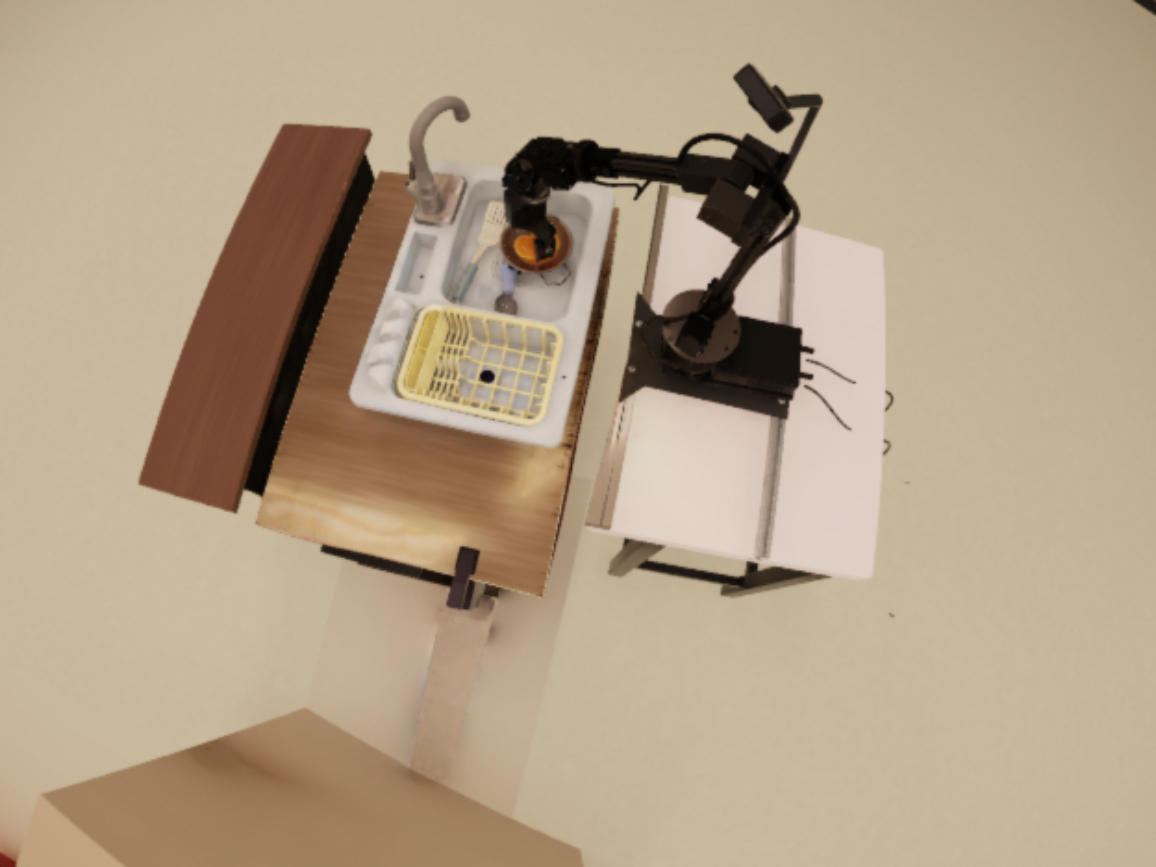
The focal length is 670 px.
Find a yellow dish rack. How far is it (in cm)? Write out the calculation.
Location: (438, 326)
Endpoints: (407, 347), (555, 379)
Span in the image = √((555 - 407)² + (379 - 347)²) = 151 px
Actual span ≈ 18.9 cm
Depth = focal length · actual span / span in the image = 670 · 18.9 / 151 = 83.9 cm
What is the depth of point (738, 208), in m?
0.540
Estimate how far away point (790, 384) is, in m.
0.852
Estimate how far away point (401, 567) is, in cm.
122.5
